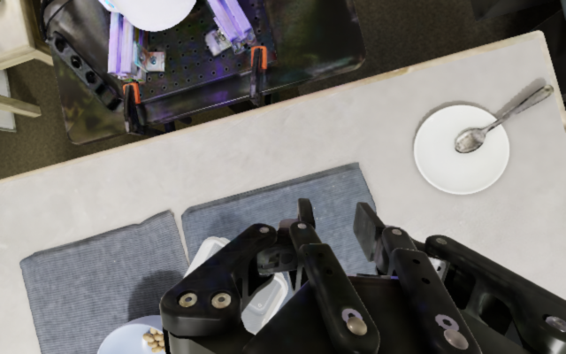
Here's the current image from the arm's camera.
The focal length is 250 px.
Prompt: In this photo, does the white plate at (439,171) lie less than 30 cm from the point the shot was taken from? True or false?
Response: False.

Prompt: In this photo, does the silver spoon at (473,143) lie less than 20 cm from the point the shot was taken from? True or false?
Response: False.

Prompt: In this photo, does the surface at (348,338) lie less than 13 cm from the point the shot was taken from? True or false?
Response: True.

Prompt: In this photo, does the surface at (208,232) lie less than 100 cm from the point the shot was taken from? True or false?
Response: True.

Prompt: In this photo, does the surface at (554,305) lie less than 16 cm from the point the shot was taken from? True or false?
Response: True.

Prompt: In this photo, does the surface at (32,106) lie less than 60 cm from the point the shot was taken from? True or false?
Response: False.

